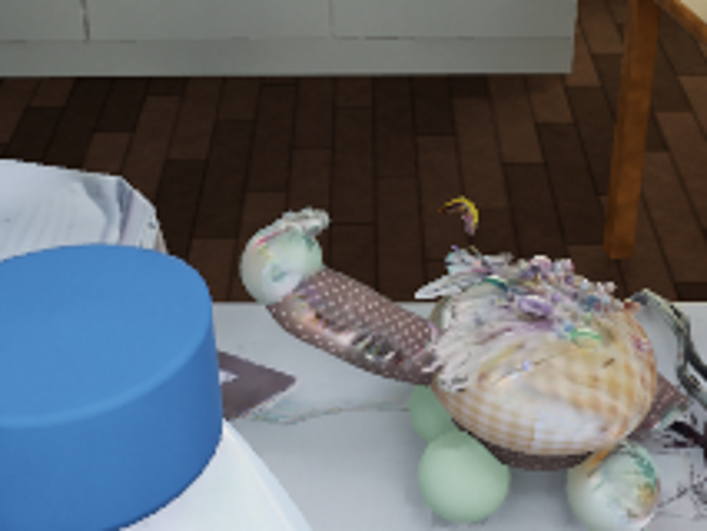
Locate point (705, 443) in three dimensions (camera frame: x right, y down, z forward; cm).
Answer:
(12.8, 6.5, 51.8)

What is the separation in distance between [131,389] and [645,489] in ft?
1.114

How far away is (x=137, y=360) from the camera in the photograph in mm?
158

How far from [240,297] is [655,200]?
27.15 inches

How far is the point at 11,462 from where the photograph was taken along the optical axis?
0.154m

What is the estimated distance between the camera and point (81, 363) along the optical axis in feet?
0.517

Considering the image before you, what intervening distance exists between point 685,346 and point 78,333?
38.8cm

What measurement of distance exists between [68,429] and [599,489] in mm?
338

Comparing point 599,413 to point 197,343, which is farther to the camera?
point 599,413

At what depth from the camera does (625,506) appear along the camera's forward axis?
1.519 ft

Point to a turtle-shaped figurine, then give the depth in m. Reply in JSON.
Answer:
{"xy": [585, 370], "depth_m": 0.451}

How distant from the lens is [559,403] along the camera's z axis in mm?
446

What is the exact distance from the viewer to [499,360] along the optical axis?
0.452 m

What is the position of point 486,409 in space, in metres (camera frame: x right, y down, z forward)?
(0.042, 0.046, 0.451)

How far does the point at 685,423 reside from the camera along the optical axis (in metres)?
0.528

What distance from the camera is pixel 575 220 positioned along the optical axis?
2163 mm

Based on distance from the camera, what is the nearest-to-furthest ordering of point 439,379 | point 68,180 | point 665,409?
point 439,379
point 665,409
point 68,180

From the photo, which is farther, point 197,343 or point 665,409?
point 665,409
